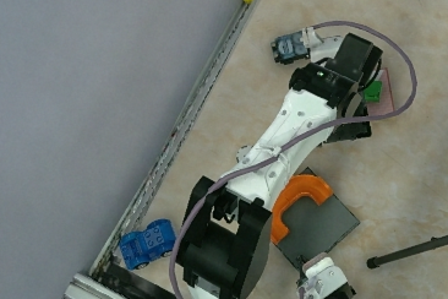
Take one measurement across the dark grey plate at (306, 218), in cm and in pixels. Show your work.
True span ~ 12.8 cm
Edges: (281, 253), (341, 201)
Apparent span = sqrt((341 - 281)**2 + (253 - 201)**2) = 79 px
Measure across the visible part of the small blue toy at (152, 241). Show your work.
True span ~ 9.8 cm
Edges: (122, 256), (176, 231)
Apparent span = sqrt((176 - 122)**2 + (256 - 231)**2) = 60 px
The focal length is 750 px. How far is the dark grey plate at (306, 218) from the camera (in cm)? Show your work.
Distance = focal length * true span / apparent span = 750 * 12.8 / 79 = 121.5 cm
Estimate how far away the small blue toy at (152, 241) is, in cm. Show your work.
Distance = focal length * true span / apparent span = 750 * 9.8 / 60 = 122.5 cm
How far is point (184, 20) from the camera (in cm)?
130.5
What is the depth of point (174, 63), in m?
1.319
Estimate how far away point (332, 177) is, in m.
1.265
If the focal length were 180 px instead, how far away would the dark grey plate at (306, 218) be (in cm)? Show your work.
Distance = focal length * true span / apparent span = 180 * 12.8 / 79 = 29.2 cm
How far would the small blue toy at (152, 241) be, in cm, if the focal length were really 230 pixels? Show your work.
Distance = focal length * true span / apparent span = 230 * 9.8 / 60 = 37.6 cm
